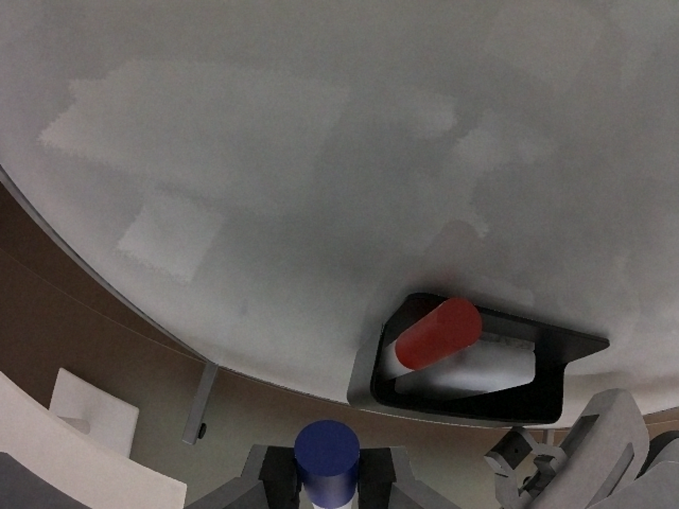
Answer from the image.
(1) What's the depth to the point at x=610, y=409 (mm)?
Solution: I'd say 133 mm.
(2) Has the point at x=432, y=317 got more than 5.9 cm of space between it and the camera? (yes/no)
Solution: yes
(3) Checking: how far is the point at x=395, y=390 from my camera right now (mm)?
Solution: I'd say 199 mm.
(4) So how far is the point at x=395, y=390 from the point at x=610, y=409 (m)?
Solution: Estimated: 0.166 m.
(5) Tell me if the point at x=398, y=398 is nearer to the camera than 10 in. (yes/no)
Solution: yes
